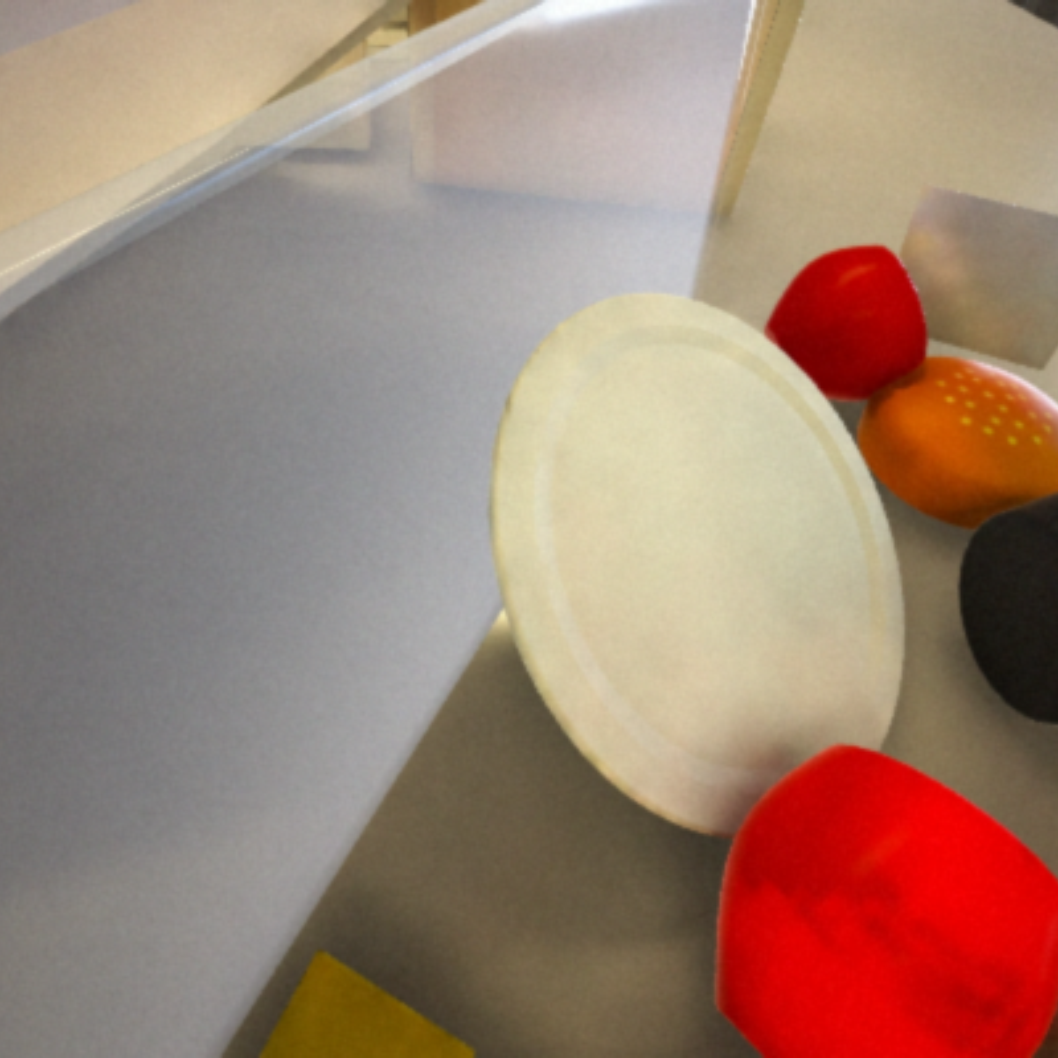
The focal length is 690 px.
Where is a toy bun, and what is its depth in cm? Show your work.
Position in the image: (998, 432)
Edge pixels: (894, 491), (1044, 394)
Span in pixels = sqrt((1044 - 894)^2 + (491 - 394)^2) = 179 px
Real span ≈ 5.2 cm
Distance from the camera = focal length * real span / span in pixels = 690 * 5.2 / 179 = 20.0 cm
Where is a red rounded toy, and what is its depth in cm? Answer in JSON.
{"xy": [924, 942], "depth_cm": 9.0}
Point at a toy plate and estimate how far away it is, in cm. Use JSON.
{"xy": [707, 609], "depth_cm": 13.7}
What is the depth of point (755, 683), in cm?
13.8
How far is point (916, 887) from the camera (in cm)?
9.3
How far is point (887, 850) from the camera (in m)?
0.097
